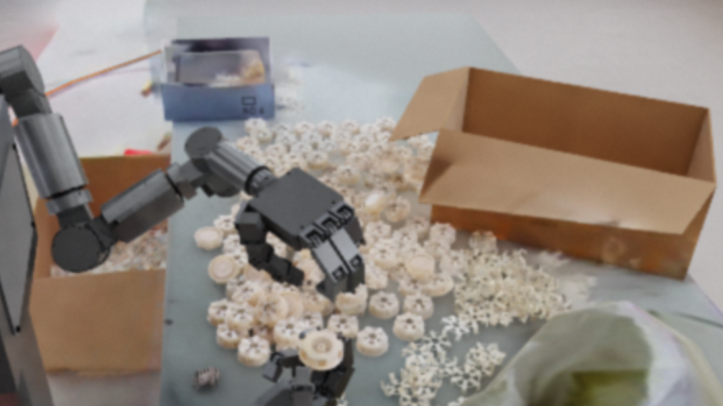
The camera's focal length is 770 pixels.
Straight-line distance, the blue carton at 244,87 to the big brown carton at 549,160: 101 centimeters.
Weighing the big brown carton at 549,160 against the blue carton at 244,87 for camera distance, the nearer is the big brown carton.
Relative to the camera, the surface at 582,354 sits at a depth of 137 centimeters.
The estimated depth of the surface at 117,158 from the camera is 272 centimeters.
Checking the surface at 28,352 against the surface at 497,165, the one with less depth is the surface at 28,352.
The range from the camera to the surface at 501,383 is 133 centimeters.
